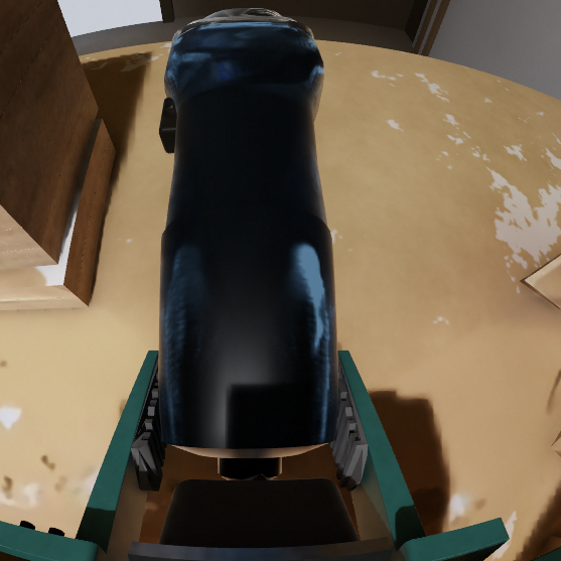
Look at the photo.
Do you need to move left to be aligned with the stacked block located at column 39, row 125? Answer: Yes.
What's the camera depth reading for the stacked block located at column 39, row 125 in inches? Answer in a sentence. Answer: Its depth is about 5.3 inches.
